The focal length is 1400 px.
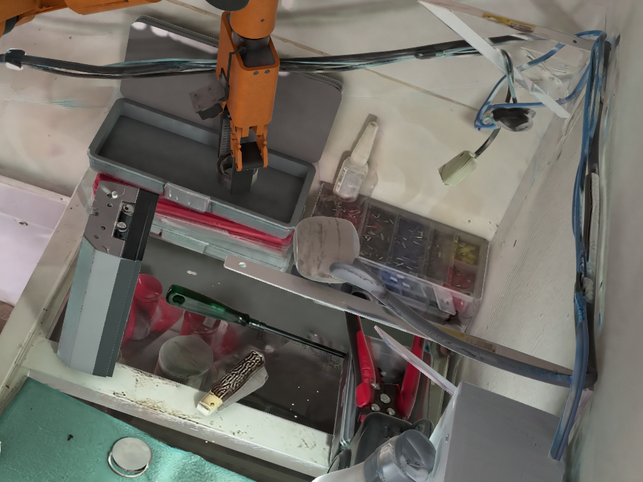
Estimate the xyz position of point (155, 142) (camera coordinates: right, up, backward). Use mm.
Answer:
(-185, 109, -1550)

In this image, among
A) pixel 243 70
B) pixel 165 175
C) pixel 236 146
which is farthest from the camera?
pixel 165 175

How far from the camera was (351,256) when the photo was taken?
3.226 feet

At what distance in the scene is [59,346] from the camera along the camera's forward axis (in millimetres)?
1384

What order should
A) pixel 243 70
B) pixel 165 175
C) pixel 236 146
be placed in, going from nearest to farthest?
pixel 243 70 → pixel 236 146 → pixel 165 175

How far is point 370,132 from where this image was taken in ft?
4.986

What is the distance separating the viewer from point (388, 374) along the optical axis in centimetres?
143.1

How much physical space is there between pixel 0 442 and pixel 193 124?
0.451m

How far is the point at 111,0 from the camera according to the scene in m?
1.292

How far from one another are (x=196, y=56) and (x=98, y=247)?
30.7cm

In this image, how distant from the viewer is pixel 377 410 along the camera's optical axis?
1.366 meters

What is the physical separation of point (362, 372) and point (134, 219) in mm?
277

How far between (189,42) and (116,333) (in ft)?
1.100

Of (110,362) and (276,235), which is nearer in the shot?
(110,362)

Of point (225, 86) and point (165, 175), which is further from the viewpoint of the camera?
point (165, 175)

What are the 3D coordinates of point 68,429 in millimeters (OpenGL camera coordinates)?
(-242, -180, -1328)

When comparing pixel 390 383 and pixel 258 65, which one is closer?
pixel 258 65

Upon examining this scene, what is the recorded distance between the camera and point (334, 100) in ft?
4.902

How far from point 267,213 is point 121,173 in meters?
0.164

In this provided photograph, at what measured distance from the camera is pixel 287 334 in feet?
4.881

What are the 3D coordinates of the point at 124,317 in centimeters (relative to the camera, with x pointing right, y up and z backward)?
(-18.9, -7.3, -133.1)

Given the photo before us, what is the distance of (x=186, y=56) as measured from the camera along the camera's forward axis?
1498 mm

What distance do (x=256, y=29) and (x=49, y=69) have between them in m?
0.281
